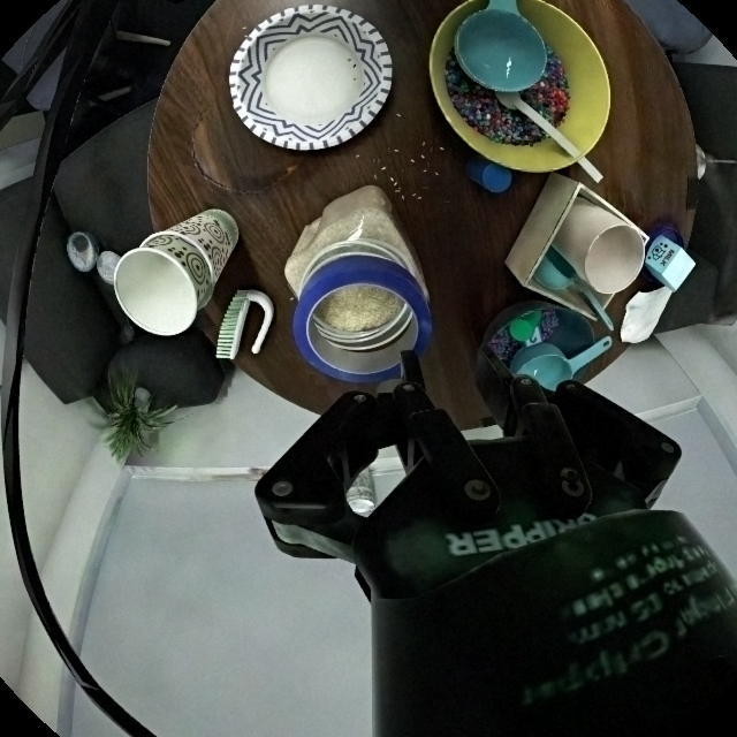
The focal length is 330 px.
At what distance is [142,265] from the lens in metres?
0.25

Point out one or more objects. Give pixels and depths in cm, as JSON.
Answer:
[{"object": "open jar", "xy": [375, 236], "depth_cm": 23.1}, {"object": "teal scoop", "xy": [487, 42], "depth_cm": 17.8}, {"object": "yellow bowl", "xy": [593, 99], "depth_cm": 18.8}, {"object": "blue ring", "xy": [409, 290], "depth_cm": 20.8}, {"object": "cup", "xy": [217, 238], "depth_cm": 28.1}]

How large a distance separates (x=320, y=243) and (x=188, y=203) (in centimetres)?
21.5

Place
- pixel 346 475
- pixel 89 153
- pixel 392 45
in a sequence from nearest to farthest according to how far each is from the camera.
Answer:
pixel 346 475 → pixel 392 45 → pixel 89 153

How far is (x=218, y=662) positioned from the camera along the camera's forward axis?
0.61 meters

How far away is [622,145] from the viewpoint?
24.8cm

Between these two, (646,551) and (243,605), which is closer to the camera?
(646,551)

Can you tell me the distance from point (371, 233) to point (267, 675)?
1028 millimetres

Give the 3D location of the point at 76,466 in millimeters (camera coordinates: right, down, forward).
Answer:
(-1425, 481, 1121)

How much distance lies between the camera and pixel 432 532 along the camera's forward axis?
6.6cm

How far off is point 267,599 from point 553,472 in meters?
1.01

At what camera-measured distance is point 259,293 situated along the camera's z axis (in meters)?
0.39

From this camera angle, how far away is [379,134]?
275 mm

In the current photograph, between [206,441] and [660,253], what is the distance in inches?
56.50

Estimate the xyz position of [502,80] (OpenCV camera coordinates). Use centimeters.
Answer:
(12.2, -26.1, 20.1)

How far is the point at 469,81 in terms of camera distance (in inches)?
8.48

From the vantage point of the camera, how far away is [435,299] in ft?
1.35

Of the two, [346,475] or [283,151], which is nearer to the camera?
[346,475]
